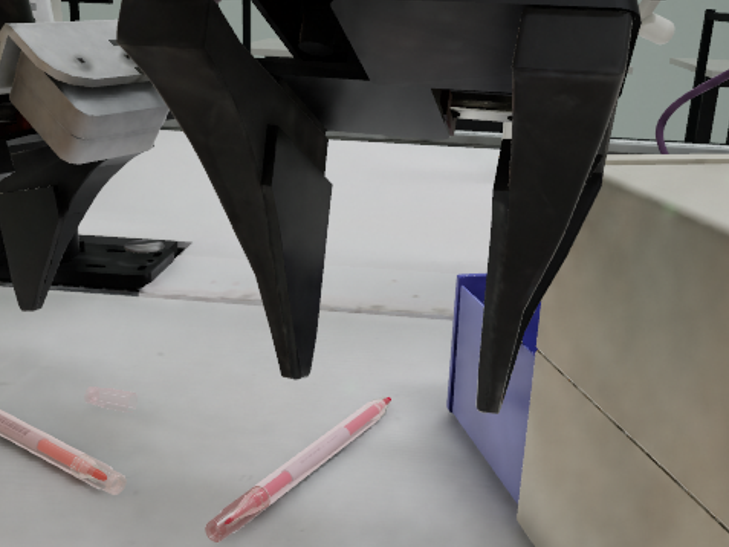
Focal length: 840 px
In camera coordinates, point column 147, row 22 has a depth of 18.0cm.
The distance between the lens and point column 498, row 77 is 20.1cm.
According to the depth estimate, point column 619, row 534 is 28.3cm from the camera.
